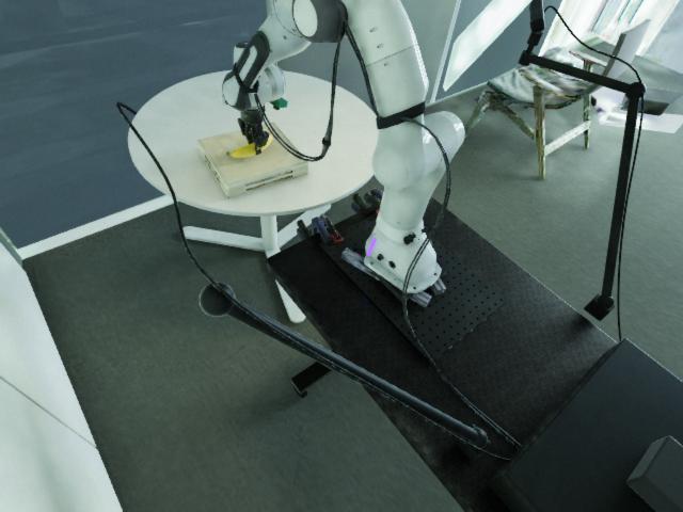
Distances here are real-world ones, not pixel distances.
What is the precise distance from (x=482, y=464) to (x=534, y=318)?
423 millimetres

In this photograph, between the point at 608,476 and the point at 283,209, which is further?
the point at 283,209

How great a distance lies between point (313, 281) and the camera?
1080mm

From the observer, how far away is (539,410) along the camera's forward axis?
0.906 metres

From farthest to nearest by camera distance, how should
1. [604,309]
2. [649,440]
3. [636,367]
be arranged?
1. [604,309]
2. [636,367]
3. [649,440]

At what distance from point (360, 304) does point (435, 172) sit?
15.17 inches

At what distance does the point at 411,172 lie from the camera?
781 millimetres

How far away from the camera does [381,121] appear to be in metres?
0.796

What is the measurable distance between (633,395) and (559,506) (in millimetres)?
315

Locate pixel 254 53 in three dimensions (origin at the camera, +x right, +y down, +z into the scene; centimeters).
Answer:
(-20.7, -48.1, 95.2)

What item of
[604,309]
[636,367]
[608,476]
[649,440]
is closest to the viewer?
[608,476]

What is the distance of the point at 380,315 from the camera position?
3.379 ft

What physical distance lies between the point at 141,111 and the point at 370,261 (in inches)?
46.90

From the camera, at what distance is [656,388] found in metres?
0.866

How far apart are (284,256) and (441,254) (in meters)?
0.454

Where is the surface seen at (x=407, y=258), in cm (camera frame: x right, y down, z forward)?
(16.4, 0.7, 99.7)

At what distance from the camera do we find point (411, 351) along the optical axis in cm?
97.1

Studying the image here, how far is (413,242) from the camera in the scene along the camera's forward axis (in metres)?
1.000

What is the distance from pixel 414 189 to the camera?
3.007 ft

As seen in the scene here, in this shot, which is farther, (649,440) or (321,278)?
(321,278)

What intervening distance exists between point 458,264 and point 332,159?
2.138ft

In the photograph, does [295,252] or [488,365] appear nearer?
[488,365]

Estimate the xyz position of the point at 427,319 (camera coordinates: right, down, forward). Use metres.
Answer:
(0.219, 0.162, 1.019)
